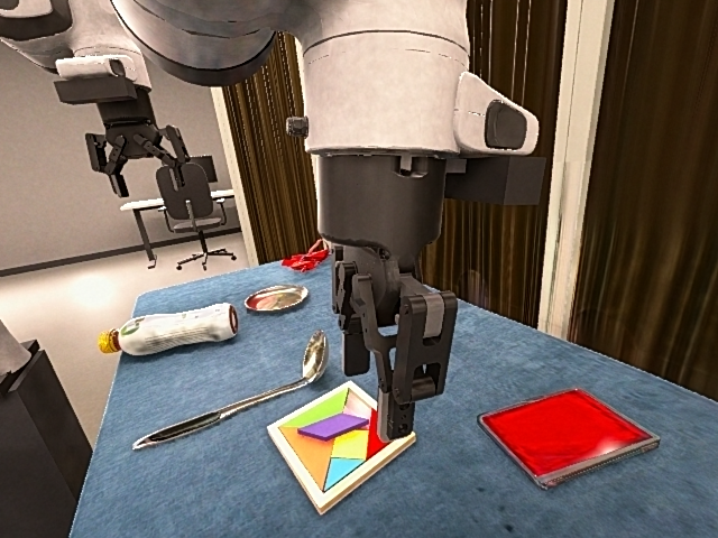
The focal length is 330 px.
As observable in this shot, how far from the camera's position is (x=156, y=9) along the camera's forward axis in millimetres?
138

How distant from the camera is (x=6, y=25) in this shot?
0.419 m

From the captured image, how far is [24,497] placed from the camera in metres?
0.542

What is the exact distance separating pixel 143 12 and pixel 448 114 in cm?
14.6

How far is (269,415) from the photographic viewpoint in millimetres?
394

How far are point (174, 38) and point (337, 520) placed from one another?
13.84 inches

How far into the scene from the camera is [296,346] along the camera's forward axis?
0.535 metres

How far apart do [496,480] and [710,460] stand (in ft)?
0.624

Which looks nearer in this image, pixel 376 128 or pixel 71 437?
pixel 376 128

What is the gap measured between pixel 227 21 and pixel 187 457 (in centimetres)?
39.2

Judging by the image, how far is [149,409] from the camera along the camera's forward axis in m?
0.425

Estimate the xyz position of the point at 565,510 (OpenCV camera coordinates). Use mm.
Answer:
(166, 194, 262)

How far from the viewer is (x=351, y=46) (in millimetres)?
140

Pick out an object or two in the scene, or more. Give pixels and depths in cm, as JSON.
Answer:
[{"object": "white bottle", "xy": [160, 333], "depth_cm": 53.8}, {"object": "silver metal plate", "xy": [273, 300], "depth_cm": 72.4}, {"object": "metal ladle", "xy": [311, 365], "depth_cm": 46.6}, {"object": "tangram board", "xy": [356, 406], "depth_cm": 39.1}, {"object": "red case", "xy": [564, 425], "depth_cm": 32.8}]

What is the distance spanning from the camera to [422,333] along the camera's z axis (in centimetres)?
15.0

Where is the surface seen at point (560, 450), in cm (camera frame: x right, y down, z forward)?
(18.7, 16.8, 30.2)

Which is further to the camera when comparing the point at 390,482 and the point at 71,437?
the point at 71,437

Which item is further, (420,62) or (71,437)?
(71,437)
